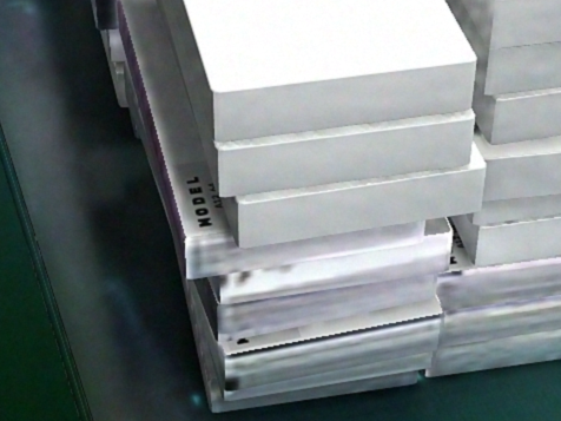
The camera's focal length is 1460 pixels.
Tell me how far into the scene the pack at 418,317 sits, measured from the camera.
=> 0.670m.
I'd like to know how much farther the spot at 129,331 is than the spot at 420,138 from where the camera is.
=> 0.179m.
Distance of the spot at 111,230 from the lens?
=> 0.824m.
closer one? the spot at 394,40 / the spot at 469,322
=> The spot at 394,40.
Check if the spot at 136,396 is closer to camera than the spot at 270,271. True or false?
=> False.
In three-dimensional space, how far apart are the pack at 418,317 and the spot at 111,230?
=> 0.224m.
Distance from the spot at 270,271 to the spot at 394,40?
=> 0.119m.
